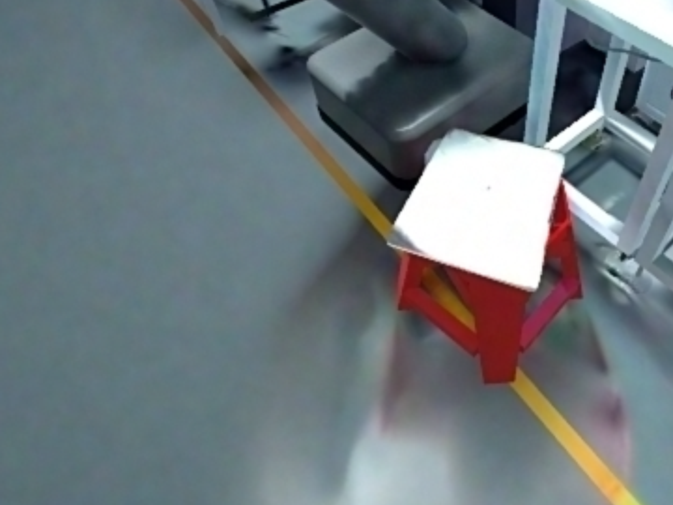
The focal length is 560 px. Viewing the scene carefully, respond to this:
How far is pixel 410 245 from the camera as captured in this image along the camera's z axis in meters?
1.064

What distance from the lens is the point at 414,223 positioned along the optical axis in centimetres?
108.9

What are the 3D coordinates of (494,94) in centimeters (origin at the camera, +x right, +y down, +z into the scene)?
(44.0, -44.2, 147.2)

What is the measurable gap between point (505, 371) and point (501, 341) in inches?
4.54

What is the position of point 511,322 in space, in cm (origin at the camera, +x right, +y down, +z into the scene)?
(36.4, 14.7, 112.6)

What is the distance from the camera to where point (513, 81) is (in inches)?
58.33

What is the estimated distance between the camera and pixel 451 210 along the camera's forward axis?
108.6cm

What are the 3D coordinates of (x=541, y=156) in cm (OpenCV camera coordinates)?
(43.4, -20.3, 111.0)

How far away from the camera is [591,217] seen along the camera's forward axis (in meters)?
1.306

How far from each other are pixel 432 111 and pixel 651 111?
72.0 cm

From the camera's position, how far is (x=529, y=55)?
4.824ft

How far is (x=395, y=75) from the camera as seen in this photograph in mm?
1518

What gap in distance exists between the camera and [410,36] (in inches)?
54.27

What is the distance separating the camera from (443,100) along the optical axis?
56.31 inches
